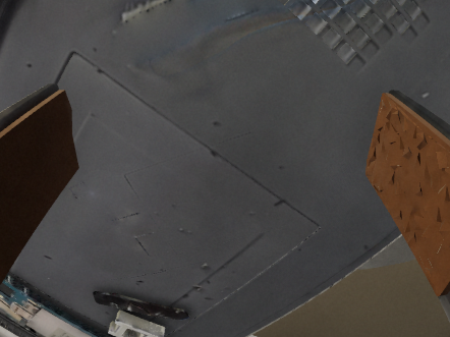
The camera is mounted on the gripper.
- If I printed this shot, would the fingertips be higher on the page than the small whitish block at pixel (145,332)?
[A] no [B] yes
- B
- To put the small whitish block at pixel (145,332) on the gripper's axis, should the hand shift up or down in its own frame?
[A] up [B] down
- B
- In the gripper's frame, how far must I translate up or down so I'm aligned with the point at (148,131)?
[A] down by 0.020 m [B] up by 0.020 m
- A
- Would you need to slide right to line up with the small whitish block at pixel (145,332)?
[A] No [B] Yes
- A
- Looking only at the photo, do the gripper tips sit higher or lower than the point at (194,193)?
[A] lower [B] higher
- B
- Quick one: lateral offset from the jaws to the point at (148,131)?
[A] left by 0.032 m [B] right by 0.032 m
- A
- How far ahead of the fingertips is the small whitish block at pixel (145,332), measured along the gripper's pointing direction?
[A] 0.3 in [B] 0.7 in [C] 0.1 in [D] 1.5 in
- D
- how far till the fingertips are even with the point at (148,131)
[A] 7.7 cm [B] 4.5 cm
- B
